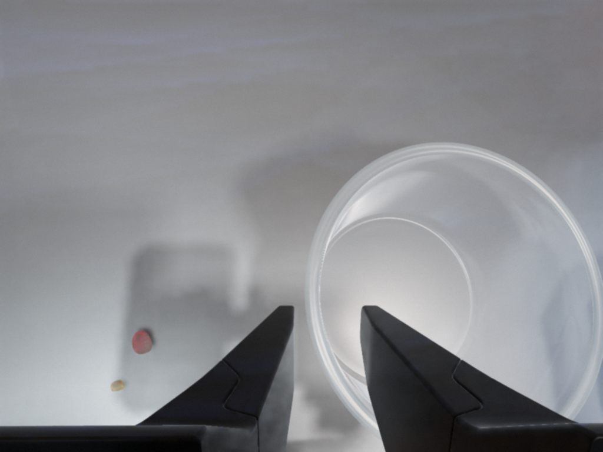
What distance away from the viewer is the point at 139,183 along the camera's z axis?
0.18m

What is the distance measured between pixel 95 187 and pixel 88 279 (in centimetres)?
4.1

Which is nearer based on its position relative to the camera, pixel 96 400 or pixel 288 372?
pixel 288 372

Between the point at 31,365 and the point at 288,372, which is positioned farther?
the point at 31,365

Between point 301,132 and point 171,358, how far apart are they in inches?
4.76

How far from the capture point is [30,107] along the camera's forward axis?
0.605 feet

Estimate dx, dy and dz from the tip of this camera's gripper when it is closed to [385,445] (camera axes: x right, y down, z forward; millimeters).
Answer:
(11, 20, -23)

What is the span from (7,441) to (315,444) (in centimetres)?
16.3

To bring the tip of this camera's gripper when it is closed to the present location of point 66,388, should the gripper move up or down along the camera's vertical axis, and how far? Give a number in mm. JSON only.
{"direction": "down", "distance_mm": 39}

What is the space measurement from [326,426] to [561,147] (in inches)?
7.59

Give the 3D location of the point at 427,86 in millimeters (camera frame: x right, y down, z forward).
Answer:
(68, -75, 219)

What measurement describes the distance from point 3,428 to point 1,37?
0.22m

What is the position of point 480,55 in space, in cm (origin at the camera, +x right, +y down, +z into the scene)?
(10.1, -9.7, 22.8)

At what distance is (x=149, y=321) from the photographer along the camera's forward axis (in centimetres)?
17.3

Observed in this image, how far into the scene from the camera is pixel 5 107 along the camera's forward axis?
0.599 ft

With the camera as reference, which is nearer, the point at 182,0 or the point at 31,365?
the point at 31,365

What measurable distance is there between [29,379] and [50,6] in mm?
172

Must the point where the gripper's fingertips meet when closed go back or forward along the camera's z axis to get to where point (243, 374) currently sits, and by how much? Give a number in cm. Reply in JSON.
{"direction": "back", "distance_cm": 4.1}

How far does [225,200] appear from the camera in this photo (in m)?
0.19

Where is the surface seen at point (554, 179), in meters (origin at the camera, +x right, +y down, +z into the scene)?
(0.137, -0.025, 0.219)

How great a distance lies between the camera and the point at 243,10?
211 millimetres

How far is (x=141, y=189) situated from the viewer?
18.4 cm

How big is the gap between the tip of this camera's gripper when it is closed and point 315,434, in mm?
91

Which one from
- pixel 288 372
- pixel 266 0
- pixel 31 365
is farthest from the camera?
pixel 266 0

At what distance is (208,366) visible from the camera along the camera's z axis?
0.568ft

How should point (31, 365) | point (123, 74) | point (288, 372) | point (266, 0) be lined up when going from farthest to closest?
point (266, 0), point (123, 74), point (31, 365), point (288, 372)

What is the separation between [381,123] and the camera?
21.0cm
